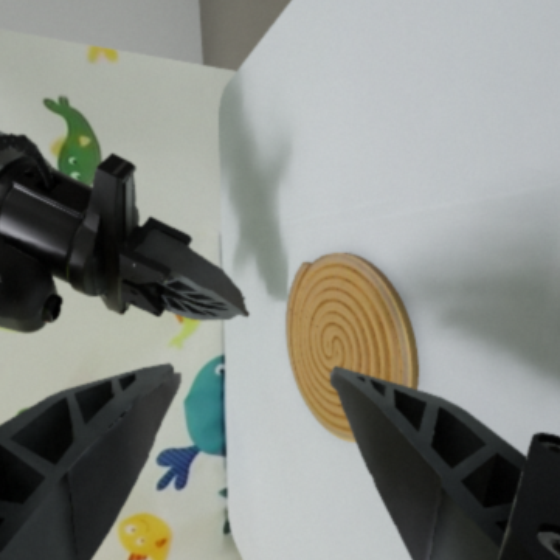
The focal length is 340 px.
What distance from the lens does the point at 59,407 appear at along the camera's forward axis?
0.077 m

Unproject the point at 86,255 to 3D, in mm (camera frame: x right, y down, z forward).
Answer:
(-120, -11, 207)

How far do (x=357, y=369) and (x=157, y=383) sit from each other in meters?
0.123

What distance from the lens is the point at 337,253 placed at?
0.664 feet

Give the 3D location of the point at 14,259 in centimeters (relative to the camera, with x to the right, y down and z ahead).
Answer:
(-15.9, -0.8, 19.9)

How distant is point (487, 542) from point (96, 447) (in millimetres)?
69

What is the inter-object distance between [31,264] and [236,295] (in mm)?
128

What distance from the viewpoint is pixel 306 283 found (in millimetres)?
233

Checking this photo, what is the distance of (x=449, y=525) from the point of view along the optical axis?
55mm

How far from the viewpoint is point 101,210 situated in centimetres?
19.9

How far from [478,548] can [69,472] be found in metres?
0.068

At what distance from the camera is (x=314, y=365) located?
229mm

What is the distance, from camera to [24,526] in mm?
45

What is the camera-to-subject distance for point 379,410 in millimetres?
79

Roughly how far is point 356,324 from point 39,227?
197 millimetres

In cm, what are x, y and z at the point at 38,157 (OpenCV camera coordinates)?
(-13.8, -6.5, 19.6)

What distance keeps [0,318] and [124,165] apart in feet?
0.365

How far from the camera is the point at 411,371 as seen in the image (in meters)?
0.156
